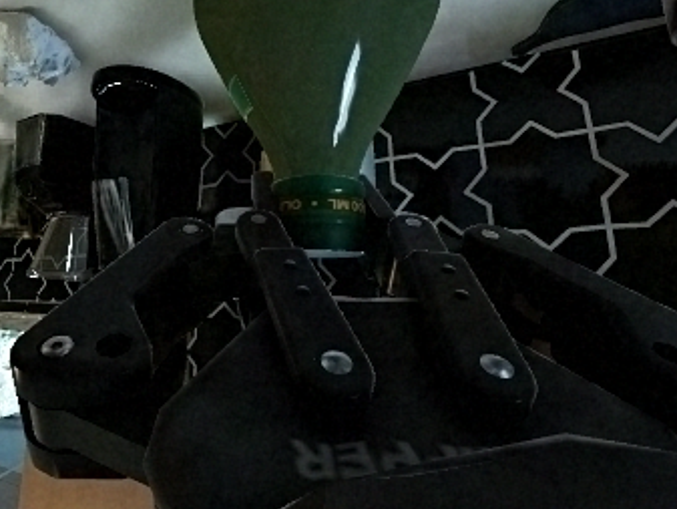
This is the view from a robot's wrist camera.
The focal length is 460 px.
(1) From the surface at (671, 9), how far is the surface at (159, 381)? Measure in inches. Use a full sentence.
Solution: The surface at (671, 9) and the surface at (159, 381) sit about 21.2 inches from each other.
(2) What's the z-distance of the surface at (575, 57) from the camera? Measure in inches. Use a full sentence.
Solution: Measured from the camera, the surface at (575, 57) is 22.8 inches away.
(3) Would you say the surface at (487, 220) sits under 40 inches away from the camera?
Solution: Yes.
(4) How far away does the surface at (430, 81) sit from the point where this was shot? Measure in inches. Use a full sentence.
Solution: From the viewpoint of this photo, the surface at (430, 81) is 24.9 inches away.
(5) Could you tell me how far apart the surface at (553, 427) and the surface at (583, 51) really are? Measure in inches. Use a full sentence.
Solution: The real-world distance between the surface at (553, 427) and the surface at (583, 51) is approximately 24.0 inches.
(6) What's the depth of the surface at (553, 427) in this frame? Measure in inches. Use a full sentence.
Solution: The surface at (553, 427) lies at roughly 3.3 inches from the camera.
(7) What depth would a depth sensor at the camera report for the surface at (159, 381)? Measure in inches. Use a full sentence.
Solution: Seen from the camera, the surface at (159, 381) lies at a depth of 21.1 inches.
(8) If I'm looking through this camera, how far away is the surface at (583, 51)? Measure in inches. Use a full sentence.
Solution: The distance from the camera to the surface at (583, 51) is 22.8 inches.
